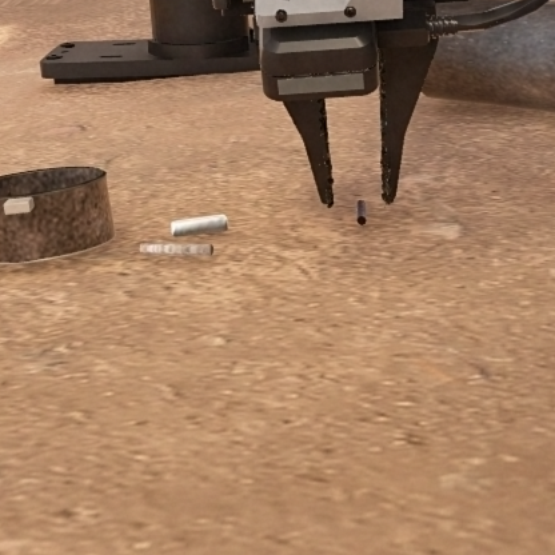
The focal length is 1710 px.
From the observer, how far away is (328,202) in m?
0.696

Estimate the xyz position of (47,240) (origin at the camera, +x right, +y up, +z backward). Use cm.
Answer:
(-9.0, 1.4, -67.3)

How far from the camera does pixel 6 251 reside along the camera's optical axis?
0.675m

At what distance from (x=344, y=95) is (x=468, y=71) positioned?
0.286m

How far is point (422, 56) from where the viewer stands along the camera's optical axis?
0.655 m

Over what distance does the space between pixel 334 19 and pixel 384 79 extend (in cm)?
7.3

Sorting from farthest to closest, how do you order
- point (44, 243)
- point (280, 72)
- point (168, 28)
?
point (168, 28) → point (44, 243) → point (280, 72)

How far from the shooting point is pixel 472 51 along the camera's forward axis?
34.29 inches

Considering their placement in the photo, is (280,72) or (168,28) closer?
(280,72)

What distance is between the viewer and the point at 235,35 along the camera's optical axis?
107.6 cm

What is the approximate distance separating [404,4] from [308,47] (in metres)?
0.081

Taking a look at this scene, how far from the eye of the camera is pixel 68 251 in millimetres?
677

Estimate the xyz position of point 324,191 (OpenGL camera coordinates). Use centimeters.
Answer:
(1.9, 3.5, -69.5)

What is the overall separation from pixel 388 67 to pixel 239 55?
0.420m

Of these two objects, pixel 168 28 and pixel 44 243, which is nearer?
pixel 44 243

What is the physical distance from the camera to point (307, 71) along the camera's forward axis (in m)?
0.596

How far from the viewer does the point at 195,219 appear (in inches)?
27.56

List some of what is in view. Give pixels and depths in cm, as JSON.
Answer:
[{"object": "rusty brown ring", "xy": [4, 228], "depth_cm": 67.3}]
